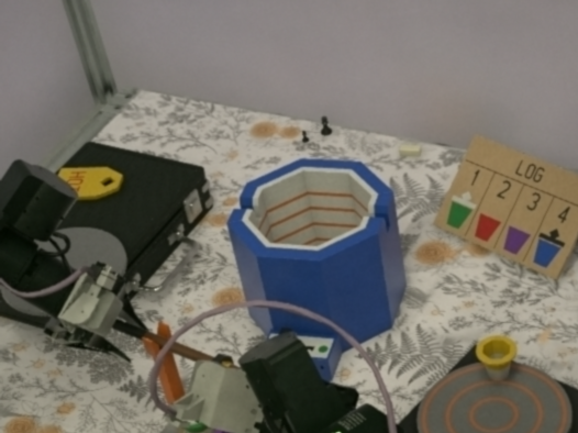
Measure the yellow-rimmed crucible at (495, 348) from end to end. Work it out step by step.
Physical span ≈ 4.3 cm
Opposite edges: (487, 372), (501, 336)
Span in pixels = sqrt((501 - 487)^2 + (372 - 336)^2) = 39 px
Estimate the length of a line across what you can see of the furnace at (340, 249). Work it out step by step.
Physical span ≈ 19.6 cm
Opposite edges: (237, 264), (400, 241)
Span in pixels = sqrt((400 - 237)^2 + (264 - 241)^2) = 165 px
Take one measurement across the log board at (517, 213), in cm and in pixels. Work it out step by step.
Physical span ≈ 12.8 cm
Opposite edges: (499, 254), (541, 160)
Span in pixels = sqrt((541 - 499)^2 + (254 - 160)^2) = 103 px
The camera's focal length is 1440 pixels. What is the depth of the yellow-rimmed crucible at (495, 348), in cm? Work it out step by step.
Depth = focal length * physical span / span in pixels = 1440 * 4.3 / 39 = 158.8 cm
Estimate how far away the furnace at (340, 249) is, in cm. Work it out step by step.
Depth = focal length * physical span / span in pixels = 1440 * 19.6 / 165 = 171.1 cm
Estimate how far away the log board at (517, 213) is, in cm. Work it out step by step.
Depth = focal length * physical span / span in pixels = 1440 * 12.8 / 103 = 179.0 cm
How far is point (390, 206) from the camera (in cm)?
167.7
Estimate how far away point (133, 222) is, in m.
1.85
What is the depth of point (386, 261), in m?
1.68
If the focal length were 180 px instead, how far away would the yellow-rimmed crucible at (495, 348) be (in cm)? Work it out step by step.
Depth = focal length * physical span / span in pixels = 180 * 4.3 / 39 = 19.8 cm
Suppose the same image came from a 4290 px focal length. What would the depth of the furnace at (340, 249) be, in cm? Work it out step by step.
Depth = focal length * physical span / span in pixels = 4290 * 19.6 / 165 = 509.6 cm
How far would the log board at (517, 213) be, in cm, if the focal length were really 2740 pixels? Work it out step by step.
Depth = focal length * physical span / span in pixels = 2740 * 12.8 / 103 = 340.5 cm
